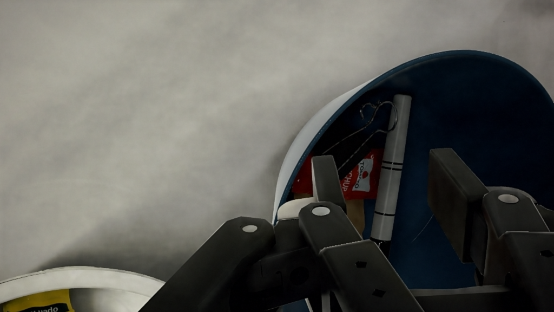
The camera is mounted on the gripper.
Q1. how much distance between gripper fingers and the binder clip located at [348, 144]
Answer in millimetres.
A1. 100 mm

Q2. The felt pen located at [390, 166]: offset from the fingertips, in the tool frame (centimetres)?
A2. Right by 2.6 cm, then down by 3.8 cm, then forward by 9.5 cm

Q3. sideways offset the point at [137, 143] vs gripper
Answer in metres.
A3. Left by 0.105 m

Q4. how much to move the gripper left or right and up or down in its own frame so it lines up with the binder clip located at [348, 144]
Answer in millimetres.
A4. Right by 2 mm, then down by 25 mm

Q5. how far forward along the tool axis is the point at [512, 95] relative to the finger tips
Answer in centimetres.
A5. 8.9 cm

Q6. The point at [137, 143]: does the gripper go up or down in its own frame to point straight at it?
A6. Down

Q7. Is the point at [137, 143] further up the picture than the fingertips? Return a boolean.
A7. True

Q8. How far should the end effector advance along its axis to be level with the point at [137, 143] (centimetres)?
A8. 6.6 cm

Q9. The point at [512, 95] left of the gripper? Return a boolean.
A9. False

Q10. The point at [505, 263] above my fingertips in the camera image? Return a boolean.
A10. False

